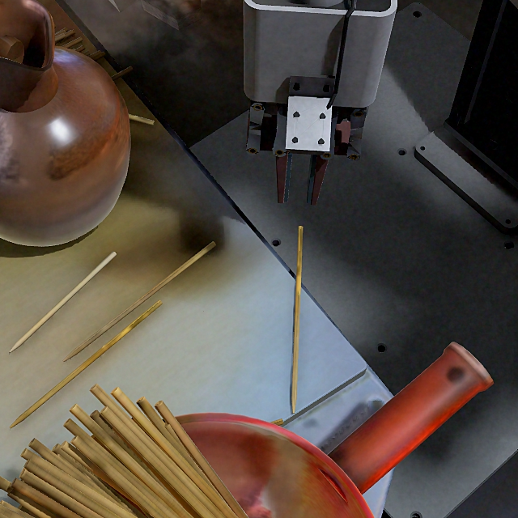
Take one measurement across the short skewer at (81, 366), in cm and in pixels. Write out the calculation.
True span ≈ 14.1 cm
Edges: (9, 427), (160, 301)
Apparent span = sqrt((160 - 9)^2 + (427 - 301)^2) = 197 px
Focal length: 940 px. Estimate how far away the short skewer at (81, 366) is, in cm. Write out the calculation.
Distance from the camera = focal length * true span / apparent span = 940 * 14.1 / 197 = 67.3 cm
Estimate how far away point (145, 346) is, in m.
0.690
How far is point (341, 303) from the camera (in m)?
1.112
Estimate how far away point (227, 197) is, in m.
0.772
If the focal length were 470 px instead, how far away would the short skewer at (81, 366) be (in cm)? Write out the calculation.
Distance from the camera = focal length * true span / apparent span = 470 * 14.1 / 197 = 33.6 cm
